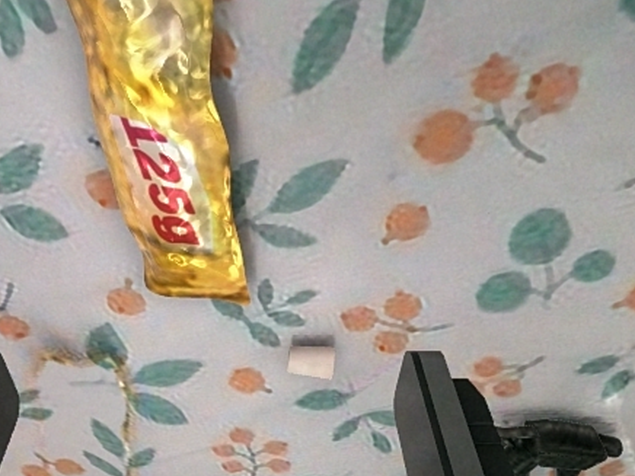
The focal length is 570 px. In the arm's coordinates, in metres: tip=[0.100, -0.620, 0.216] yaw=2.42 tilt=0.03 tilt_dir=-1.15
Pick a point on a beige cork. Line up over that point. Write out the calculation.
Beige cork: pixel (310, 366)
Going straight down, the gripper lands at: (241, 88)
Error right in the picture ~ 0.039 m
Error up in the picture ~ -0.163 m
Picture right, in the arm's axes = (cos(yaw), sin(yaw)) = (cos(2.42), sin(2.42)) = (-0.751, 0.661)
Picture up, in the arm's axes = (-sin(yaw), cos(yaw)) = (-0.661, -0.751)
Move = error right * picture right + error up * picture up = 0.039 * (-0.751, 0.661) + (-0.163) * (-0.661, -0.751) = (0.078, 0.148) m
Goal = tip + move = (0.100, -0.620) + (0.078, 0.148) = (0.178, -0.472) m
Length of the move = sqrt(0.078**2 + 0.148**2) = 0.167 m
Lined up before moving (within 0.02 m)? 0.167 >= 0.02, so no
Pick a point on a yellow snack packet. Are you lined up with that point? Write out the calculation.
Yellow snack packet: pixel (174, 200)
Going straight down, the gripper lands at: (241, 88)
Error right in the picture ~ -0.029 m
Error up in the picture ~ -0.039 m
Picture right, in the arm's axes = (cos(yaw), sin(yaw)) = (cos(2.42), sin(2.42)) = (-0.751, 0.661)
Picture up, in the arm's axes = (-sin(yaw), cos(yaw)) = (-0.661, -0.751)
Move = error right * picture right + error up * picture up = -0.029 * (-0.751, 0.661) + (-0.039) * (-0.661, -0.751) = (0.048, 0.010) m
Goal = tip + move = (0.100, -0.620) + (0.048, 0.010) = (0.148, -0.610) m
Length of the move = sqrt(0.048**2 + 0.010**2) = 0.049 m
Lined up (within 0.02 m)? 0.049 >= 0.02, so no
